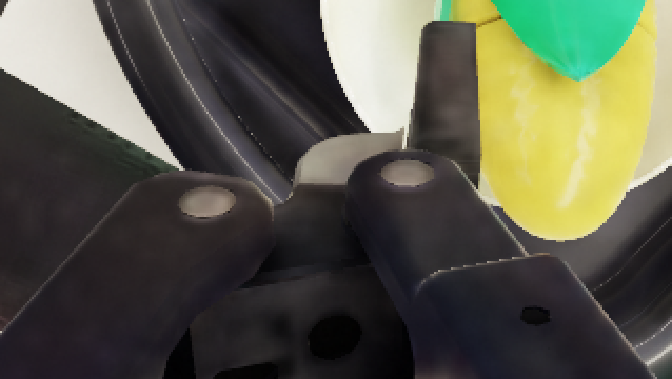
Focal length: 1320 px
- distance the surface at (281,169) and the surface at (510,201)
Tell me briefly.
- roughly 5.4 cm
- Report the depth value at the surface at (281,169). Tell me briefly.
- Roughly 26.5 cm.
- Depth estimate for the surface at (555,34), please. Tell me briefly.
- Maybe 22.0 cm.
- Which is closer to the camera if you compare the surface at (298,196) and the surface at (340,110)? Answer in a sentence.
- That's the surface at (298,196).
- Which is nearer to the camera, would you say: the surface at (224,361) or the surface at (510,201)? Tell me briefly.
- Should be the surface at (224,361).
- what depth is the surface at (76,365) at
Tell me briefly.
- Approximately 10.0 cm.
